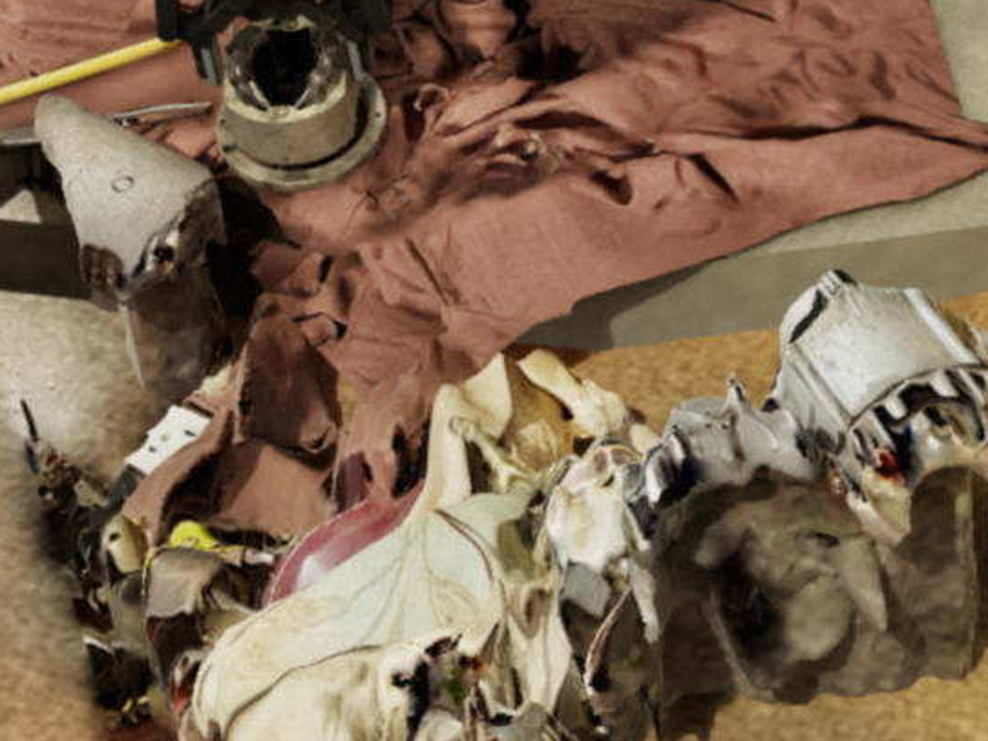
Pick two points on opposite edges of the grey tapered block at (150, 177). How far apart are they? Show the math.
Real span ≈ 8.5 cm
Endpoints: (67, 206), (198, 162)
Apparent span = √((198 − 67)² + (206 − 162)²) = 138 px
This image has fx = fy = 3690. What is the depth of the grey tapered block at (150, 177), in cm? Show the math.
Depth = focal length × real span ÷ apparent span = 3690 × 8.5 ÷ 138 = 227.3 cm
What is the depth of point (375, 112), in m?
2.39
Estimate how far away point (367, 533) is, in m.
2.22
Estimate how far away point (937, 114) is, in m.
2.40
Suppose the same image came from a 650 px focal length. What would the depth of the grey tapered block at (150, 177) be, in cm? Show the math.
Depth = focal length × real span ÷ apparent span = 650 × 8.5 ÷ 138 = 40.0 cm
